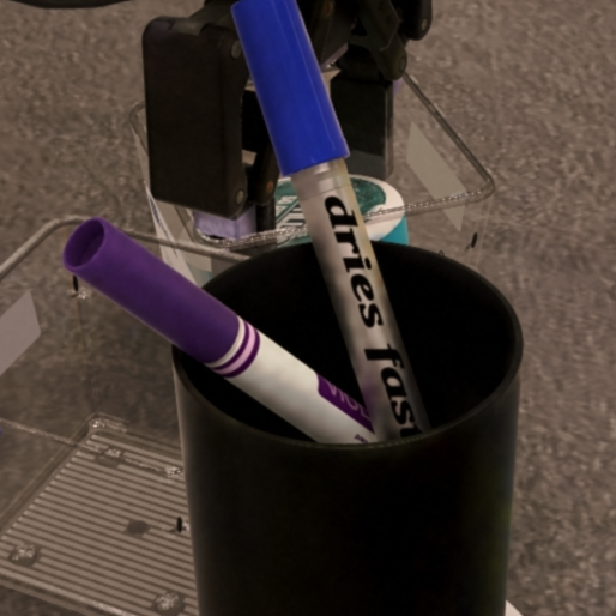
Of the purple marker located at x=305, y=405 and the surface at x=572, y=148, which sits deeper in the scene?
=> The surface at x=572, y=148.
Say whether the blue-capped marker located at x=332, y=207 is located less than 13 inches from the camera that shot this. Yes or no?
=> No.
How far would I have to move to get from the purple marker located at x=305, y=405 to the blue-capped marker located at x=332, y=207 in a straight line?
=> 1.9 inches.
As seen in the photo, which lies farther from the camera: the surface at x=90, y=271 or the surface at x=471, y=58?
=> The surface at x=471, y=58.
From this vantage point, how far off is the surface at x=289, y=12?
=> 17.6 inches.
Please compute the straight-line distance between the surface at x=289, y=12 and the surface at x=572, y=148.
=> 12.9 inches.
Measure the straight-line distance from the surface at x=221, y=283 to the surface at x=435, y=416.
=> 2.8 inches.
